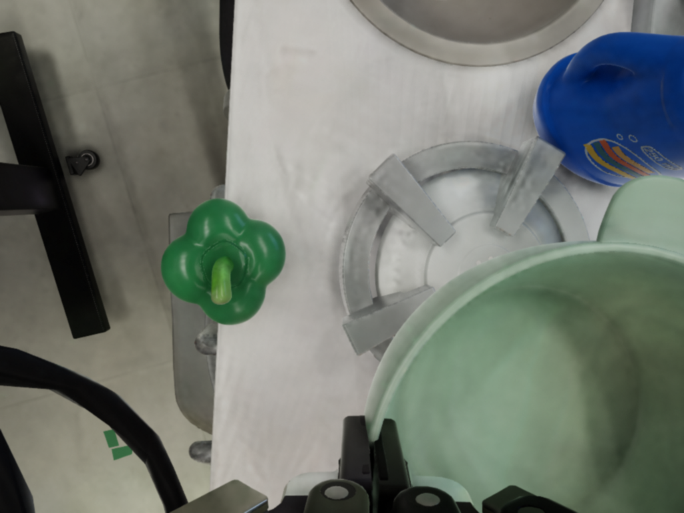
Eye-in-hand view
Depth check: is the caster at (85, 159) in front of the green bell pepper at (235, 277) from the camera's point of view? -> No.
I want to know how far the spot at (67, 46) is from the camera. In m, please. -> Maybe 1.068 m.
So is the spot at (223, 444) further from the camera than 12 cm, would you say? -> Yes.
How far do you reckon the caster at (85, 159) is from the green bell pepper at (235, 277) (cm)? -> It's about 102.0 cm.
